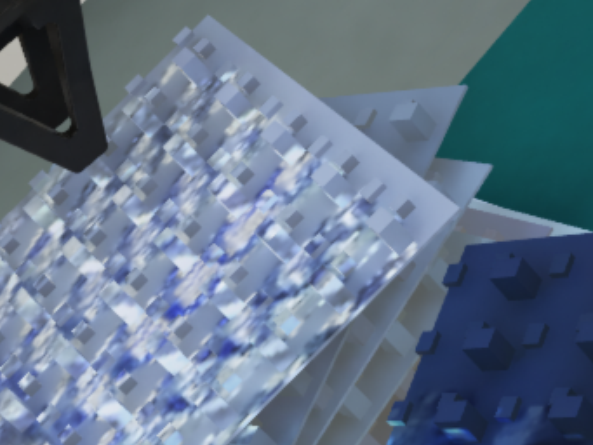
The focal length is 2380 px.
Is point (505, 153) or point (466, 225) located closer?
point (466, 225)

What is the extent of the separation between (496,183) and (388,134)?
3.01 inches

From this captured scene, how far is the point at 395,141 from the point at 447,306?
0.085 meters

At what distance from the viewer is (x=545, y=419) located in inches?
25.39

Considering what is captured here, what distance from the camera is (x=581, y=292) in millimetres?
668

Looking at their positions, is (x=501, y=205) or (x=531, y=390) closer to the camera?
(x=531, y=390)

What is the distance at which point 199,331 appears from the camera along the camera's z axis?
741 millimetres

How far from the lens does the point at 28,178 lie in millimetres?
2549

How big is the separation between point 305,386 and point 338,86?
63.26 inches

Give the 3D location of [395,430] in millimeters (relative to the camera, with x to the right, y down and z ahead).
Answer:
(28, 59, 678)

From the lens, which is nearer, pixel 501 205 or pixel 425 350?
pixel 425 350

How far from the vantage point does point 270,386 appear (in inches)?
27.64

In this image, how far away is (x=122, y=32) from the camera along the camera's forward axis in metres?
2.628

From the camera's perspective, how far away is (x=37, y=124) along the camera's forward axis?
78.7cm

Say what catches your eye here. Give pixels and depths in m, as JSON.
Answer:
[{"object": "stacked panel", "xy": [87, 341], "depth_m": 0.774}]

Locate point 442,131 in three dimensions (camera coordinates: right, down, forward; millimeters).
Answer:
(46, -29, 754)

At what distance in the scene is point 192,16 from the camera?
255.9cm

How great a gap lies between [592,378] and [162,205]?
20.0cm
